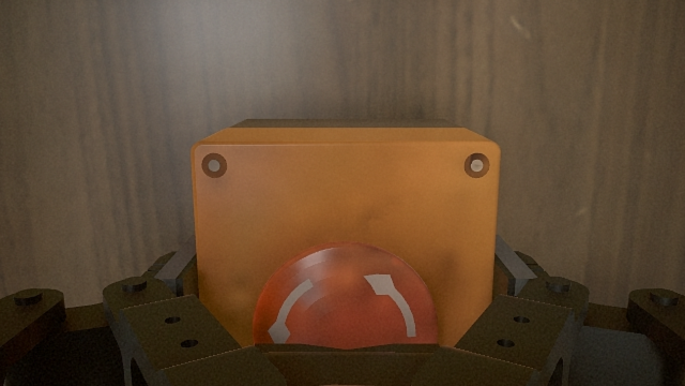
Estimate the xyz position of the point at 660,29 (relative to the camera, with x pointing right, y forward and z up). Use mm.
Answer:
(103, 183, 53)

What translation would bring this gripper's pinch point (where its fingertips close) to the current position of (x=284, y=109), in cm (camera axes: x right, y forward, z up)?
(-2.0, 2.8, 4.9)

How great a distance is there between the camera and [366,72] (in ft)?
0.612

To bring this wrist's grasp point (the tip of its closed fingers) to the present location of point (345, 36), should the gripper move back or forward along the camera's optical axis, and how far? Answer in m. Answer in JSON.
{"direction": "forward", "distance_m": 0.023}

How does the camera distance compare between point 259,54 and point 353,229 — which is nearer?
point 353,229

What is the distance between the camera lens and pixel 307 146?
12.8 centimetres

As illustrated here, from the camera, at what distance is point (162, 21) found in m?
0.183

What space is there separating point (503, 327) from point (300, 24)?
0.129 meters

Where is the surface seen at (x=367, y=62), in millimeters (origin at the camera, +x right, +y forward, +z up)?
(8, 186, 43)

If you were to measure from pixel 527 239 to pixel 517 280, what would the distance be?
8.2 cm

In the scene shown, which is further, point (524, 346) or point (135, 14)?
point (135, 14)

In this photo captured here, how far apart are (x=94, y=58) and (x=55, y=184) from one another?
1.81 inches

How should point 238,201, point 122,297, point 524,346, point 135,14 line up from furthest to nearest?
point 135,14
point 238,201
point 122,297
point 524,346

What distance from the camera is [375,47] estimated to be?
0.606ft

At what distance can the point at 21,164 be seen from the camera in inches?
7.63

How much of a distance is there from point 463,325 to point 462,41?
95 millimetres

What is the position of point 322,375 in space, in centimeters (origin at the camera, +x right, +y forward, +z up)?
(-0.3, 8.4, -2.7)

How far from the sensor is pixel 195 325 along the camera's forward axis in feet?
0.284

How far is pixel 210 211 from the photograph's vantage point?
131 mm

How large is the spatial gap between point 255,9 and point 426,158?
88 millimetres

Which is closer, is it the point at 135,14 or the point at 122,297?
the point at 122,297

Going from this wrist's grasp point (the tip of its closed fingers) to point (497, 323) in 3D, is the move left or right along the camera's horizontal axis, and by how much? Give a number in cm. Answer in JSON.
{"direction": "right", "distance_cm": 2.3}

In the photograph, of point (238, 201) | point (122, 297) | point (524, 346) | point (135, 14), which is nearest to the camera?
point (524, 346)

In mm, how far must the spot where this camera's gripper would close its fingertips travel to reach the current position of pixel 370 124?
42

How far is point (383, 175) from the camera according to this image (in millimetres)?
129

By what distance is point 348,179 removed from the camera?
129 mm

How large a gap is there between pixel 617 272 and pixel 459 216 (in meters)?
0.103
